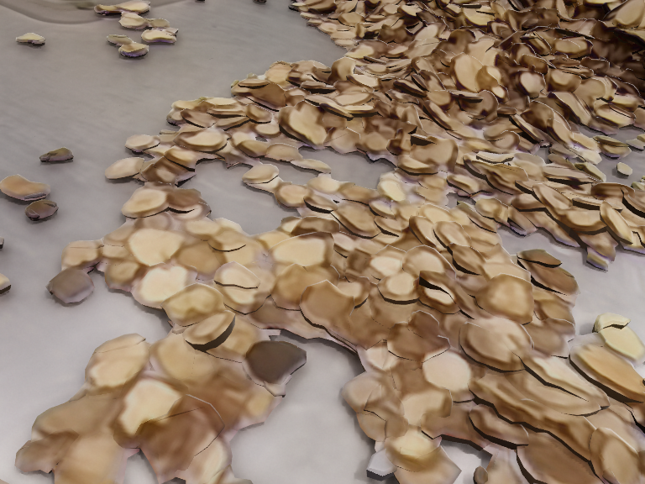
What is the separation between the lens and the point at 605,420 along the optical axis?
0.446ft

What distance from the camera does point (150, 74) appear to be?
0.264 m

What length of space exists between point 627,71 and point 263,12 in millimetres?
253

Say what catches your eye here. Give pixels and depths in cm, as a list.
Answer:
- slice [144, 143]: 20.7 cm

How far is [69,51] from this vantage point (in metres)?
0.269

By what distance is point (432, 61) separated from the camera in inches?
11.90

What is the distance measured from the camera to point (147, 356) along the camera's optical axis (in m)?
0.132

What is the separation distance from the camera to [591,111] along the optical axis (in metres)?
0.308

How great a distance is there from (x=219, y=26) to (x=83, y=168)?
182 mm

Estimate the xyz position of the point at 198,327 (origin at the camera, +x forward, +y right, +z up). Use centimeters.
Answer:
(13.7, -3.4, -2.3)

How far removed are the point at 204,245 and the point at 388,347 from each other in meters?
0.070

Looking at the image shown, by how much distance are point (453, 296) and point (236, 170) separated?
4.11 inches

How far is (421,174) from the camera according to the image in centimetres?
22.1

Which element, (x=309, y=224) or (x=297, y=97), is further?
(x=297, y=97)

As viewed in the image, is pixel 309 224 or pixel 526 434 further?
pixel 309 224

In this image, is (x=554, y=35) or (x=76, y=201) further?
(x=554, y=35)

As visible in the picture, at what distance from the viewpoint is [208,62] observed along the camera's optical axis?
28.7 centimetres

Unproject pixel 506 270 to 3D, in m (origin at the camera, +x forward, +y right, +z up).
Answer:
(0.177, 0.065, -0.010)
